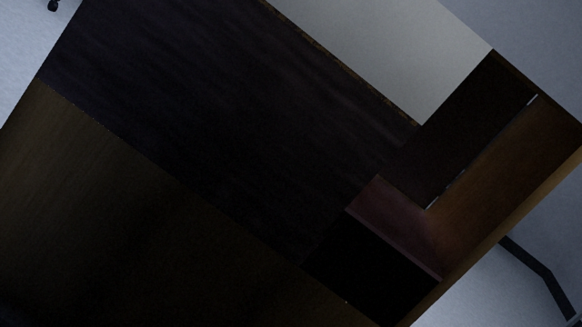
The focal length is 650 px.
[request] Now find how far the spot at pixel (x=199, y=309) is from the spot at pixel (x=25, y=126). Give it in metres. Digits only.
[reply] 0.57
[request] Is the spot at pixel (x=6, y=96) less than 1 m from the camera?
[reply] nope
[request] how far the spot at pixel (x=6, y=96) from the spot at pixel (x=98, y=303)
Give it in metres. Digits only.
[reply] 1.18
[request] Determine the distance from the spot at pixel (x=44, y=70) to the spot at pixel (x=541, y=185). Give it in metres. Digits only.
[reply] 1.07
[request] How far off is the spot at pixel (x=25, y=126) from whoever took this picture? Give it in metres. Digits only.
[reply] 1.40
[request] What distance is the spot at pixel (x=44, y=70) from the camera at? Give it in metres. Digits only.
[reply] 1.36
